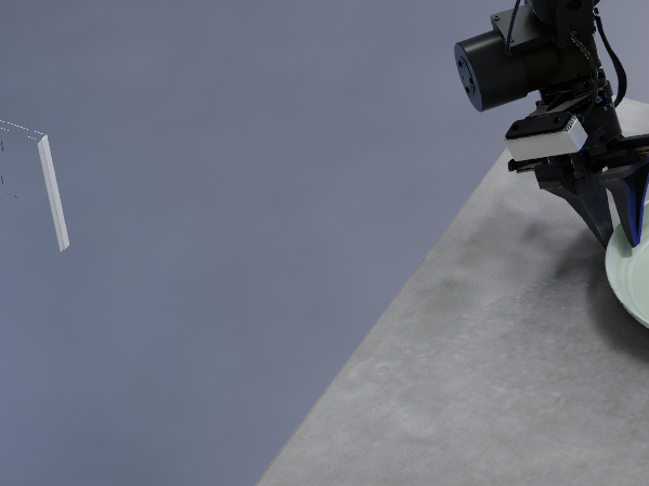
- What depth does the camera see the surface at (x=573, y=327) at?
- Approximately 1.99 metres.
- What is the distance between the surface at (x=624, y=441) and the surface at (x=151, y=236), measured point to point?
- Approximately 1.44 metres.
- Give me the depth of the surface at (x=7, y=362).
- Approximately 3.09 metres.
- Does the camera see the surface at (x=624, y=441) from a shorter distance than the surface at (x=438, y=47)? Reply YES or NO.
- YES.
- Give the depth of the surface at (x=151, y=236) relative to the camera.
- Approximately 3.25 metres.
- how far away is the surface at (x=627, y=122) from the camera in this shot
- Approximately 2.18 metres.
- What distance separates the surface at (x=422, y=35) from the camera?
- Approximately 3.52 metres.
- Can you measure the surface at (x=438, y=47) to the surface at (x=7, y=362)?
- Approximately 0.83 metres.
